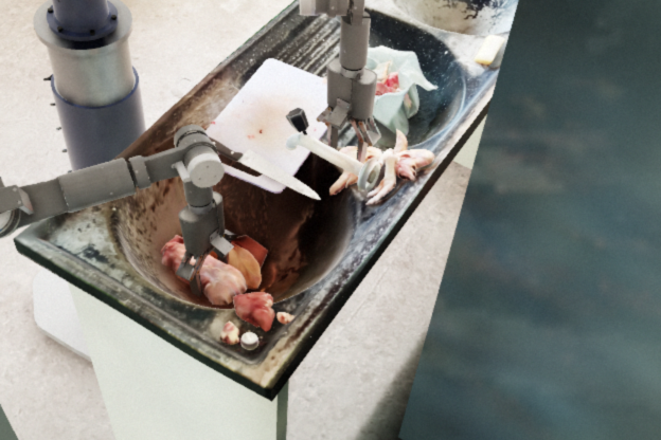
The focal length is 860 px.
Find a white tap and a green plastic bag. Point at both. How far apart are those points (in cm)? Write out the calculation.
White tap: at (367, 182), depth ≈ 136.5 cm
Green plastic bag: at (385, 107), depth ≈ 184.9 cm
Difference in the image plane ≈ 21.6 cm
Depth difference = 184.9 - 136.5 = 48.4 cm
Straight-line distance = √(difference in the image plane² + depth difference²) = √(21.6² + 48.4²) = 53.0 cm
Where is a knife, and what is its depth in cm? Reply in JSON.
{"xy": [268, 171], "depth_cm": 165.3}
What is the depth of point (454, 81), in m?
1.936
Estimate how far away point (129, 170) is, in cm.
133.9
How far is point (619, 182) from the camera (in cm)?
133.6
